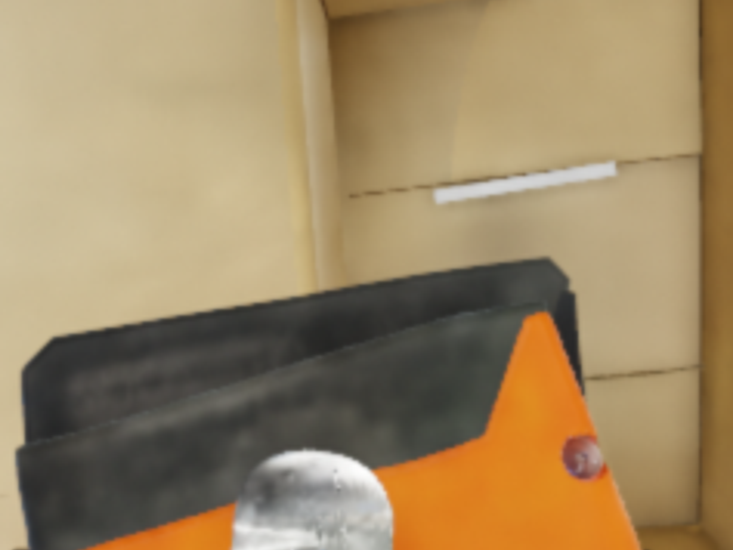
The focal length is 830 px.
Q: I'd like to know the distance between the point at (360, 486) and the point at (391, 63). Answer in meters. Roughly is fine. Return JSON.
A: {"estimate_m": 0.41}
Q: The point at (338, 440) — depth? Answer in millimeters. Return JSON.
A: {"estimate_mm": 103}
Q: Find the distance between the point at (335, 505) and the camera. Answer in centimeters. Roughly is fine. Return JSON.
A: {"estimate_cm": 10}
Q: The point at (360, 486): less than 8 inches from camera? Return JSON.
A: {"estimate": true}
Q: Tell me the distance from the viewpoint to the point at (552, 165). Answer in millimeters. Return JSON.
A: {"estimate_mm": 491}
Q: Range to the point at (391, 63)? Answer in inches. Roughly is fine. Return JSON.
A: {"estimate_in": 19}
